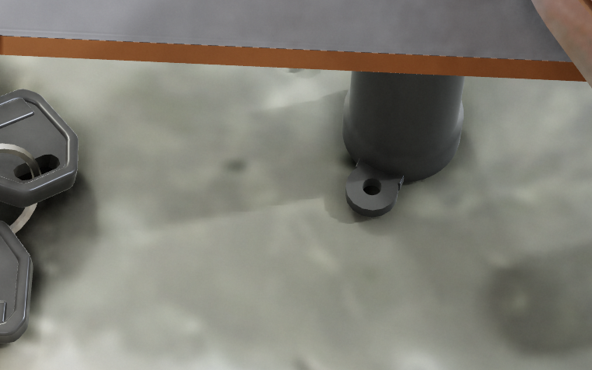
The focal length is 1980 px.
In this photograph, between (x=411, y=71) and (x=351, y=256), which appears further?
(x=351, y=256)

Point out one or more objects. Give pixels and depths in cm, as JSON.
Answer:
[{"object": "dark hollow cylinder", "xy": [405, 131], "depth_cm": 37.7}]

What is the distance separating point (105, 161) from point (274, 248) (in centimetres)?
3.9

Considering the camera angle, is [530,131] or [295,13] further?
[530,131]

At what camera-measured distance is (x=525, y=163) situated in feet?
1.30

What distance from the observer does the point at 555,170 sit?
0.40m

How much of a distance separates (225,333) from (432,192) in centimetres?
5.1

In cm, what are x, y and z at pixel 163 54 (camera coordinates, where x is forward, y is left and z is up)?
(20.6, 1.4, 1.4)

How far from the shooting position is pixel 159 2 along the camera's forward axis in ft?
0.67

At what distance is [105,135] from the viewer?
15.64 inches

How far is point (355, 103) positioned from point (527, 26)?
176mm

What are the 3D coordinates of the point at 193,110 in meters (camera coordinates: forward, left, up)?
(0.400, 0.021, 0.015)

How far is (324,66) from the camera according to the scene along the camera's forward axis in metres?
0.21

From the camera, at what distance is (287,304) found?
38.0 cm

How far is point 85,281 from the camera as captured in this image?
38.2cm

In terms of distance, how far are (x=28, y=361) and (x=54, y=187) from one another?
34 millimetres

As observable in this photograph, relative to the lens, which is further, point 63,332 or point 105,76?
point 105,76

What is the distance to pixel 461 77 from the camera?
0.37 m
